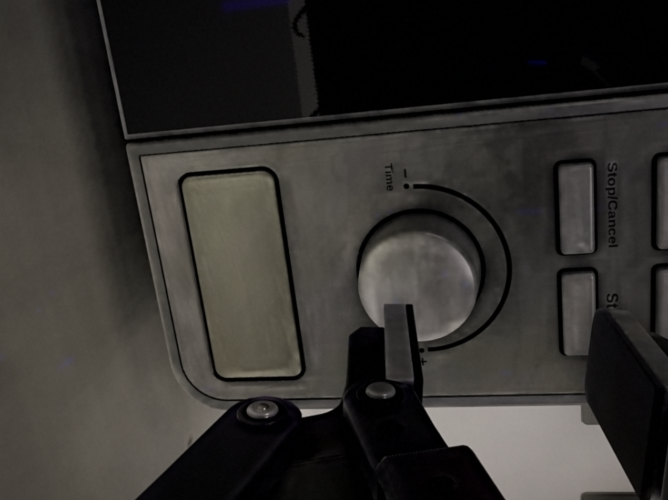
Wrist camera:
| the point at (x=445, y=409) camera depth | 55.9 cm. |
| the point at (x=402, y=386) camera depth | 12.2 cm. |
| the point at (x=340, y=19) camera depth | 17.6 cm. |
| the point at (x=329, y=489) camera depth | 11.5 cm. |
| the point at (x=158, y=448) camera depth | 23.9 cm. |
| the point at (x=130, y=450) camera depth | 22.1 cm. |
